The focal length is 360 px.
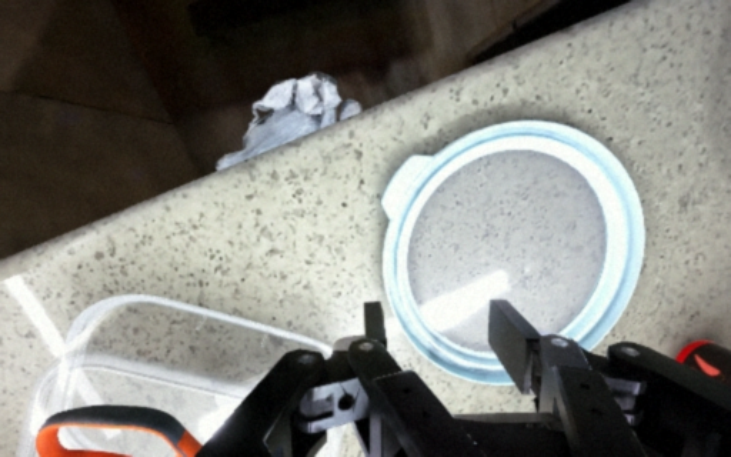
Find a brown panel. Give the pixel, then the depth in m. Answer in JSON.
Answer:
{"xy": [547, 6], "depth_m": 0.693}

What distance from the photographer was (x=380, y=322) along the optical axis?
13.9 centimetres

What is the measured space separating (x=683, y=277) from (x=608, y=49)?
0.19 m

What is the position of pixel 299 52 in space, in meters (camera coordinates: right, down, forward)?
(-0.184, -0.490, 1.013)

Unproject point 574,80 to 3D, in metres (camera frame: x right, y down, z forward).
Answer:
(0.143, -0.101, 0.248)

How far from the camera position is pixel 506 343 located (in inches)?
5.56

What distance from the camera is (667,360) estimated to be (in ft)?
0.34

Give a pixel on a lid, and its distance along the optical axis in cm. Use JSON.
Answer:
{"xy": [494, 217], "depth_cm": 25.7}

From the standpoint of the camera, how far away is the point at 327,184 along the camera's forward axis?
9.54 inches

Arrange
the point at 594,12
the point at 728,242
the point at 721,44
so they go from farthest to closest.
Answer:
the point at 594,12 → the point at 728,242 → the point at 721,44

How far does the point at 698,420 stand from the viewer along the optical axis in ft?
0.30

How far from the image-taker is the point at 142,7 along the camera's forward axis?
94.7 centimetres

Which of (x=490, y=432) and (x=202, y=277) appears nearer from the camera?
(x=490, y=432)

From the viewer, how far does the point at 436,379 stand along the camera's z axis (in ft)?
0.92

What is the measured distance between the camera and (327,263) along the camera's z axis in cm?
25.3

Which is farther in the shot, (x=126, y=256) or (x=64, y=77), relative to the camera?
(x=64, y=77)

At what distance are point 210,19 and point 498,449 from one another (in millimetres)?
1047

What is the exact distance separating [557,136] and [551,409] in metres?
0.20

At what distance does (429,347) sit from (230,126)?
0.95 meters
